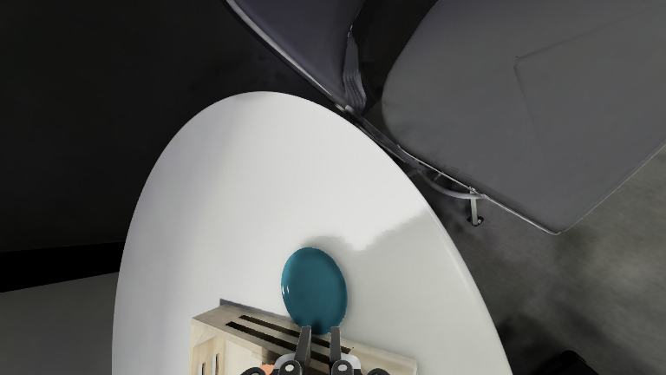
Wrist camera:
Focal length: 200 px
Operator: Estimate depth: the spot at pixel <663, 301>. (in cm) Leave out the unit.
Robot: 73.2
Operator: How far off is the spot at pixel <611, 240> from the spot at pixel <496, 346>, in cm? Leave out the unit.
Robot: 120.2
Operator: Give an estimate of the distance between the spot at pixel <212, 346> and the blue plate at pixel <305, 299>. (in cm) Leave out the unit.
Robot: 18.6
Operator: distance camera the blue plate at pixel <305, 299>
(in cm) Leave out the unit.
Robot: 25.0
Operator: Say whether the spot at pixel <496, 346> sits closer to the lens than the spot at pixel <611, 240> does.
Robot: Yes
